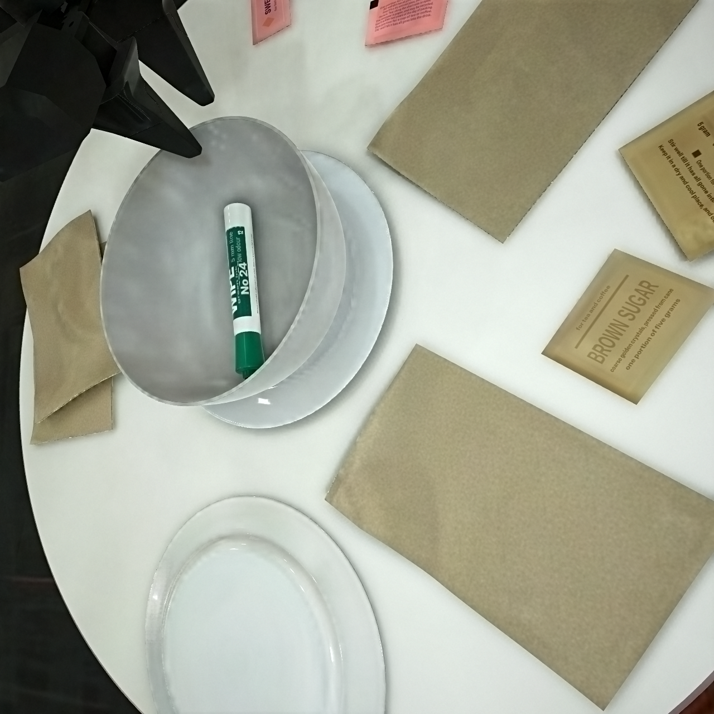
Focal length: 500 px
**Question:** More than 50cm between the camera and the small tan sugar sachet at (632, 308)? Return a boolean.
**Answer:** false

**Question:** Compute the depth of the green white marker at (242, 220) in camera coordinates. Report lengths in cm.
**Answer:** I'd say 33.6cm.

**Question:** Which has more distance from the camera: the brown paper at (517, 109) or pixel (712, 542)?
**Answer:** The brown paper at (517, 109) is the more distant one.

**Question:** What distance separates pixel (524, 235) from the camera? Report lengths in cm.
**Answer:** Its depth is about 27.1cm.

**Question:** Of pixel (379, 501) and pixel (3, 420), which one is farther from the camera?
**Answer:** Pixel (3, 420), it's more distant.

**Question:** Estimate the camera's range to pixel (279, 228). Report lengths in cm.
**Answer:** About 34.4cm.

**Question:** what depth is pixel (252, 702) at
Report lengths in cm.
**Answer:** It's 29.8cm away.

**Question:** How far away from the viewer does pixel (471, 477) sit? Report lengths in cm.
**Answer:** Approximately 26.4cm.

